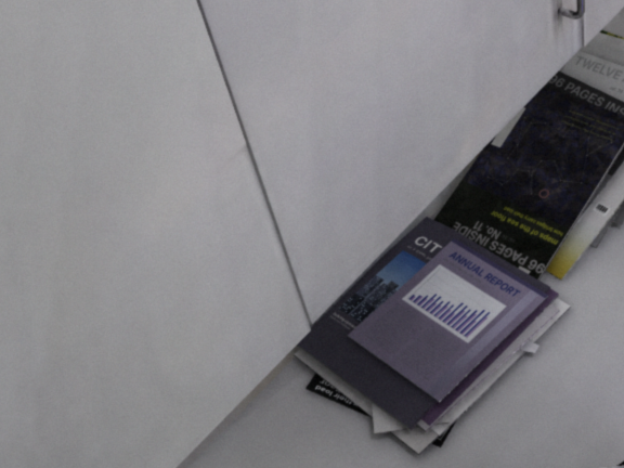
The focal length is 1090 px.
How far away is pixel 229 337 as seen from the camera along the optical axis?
905 mm

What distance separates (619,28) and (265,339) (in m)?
1.09

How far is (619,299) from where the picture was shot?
152.4 centimetres

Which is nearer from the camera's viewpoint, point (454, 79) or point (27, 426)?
point (27, 426)

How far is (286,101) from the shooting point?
2.754 feet

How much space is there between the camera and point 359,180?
0.96 m

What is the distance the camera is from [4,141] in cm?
65.6

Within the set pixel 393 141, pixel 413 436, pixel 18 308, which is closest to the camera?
pixel 18 308

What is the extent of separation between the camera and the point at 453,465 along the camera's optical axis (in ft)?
4.62

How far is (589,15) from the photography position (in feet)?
3.78

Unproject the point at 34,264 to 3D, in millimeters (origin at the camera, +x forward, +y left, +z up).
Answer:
(714, 180, -20)

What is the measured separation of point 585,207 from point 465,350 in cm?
29.1

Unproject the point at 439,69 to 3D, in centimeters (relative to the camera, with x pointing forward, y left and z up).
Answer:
(98.1, -11.5, 14.8)

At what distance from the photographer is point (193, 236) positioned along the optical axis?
0.82m

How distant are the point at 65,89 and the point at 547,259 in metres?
1.03

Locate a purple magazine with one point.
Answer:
(426,333)

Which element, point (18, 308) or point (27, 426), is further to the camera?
point (27, 426)

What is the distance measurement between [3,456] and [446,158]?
50.6cm
